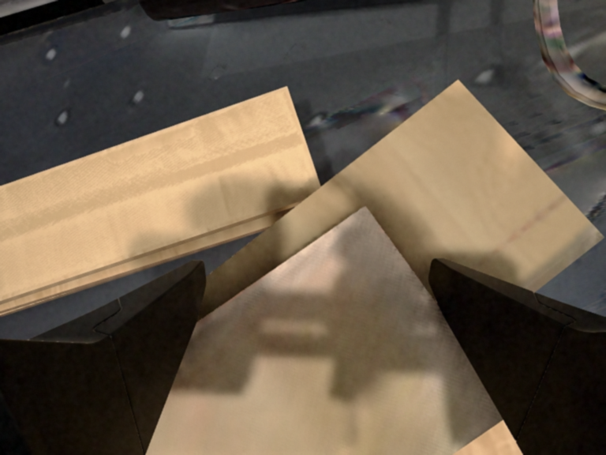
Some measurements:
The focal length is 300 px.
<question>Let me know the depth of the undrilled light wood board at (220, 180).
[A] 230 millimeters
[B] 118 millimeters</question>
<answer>[A]</answer>
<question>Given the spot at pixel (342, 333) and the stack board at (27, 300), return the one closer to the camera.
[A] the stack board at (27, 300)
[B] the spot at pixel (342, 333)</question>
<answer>[B]</answer>
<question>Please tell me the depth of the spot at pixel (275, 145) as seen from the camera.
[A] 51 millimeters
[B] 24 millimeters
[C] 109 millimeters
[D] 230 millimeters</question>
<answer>[D]</answer>
